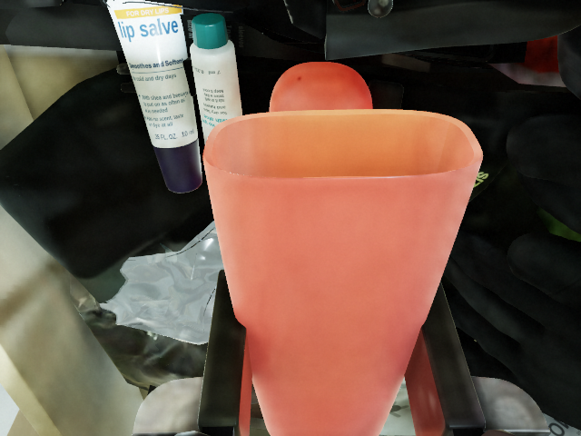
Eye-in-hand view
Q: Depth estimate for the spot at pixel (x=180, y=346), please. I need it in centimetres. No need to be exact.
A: 26 centimetres.
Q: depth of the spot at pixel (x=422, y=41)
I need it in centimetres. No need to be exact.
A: 12 centimetres.
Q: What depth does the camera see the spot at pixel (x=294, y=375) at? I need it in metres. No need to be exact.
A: 0.10 metres.
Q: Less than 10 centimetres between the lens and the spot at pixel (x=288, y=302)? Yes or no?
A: Yes.
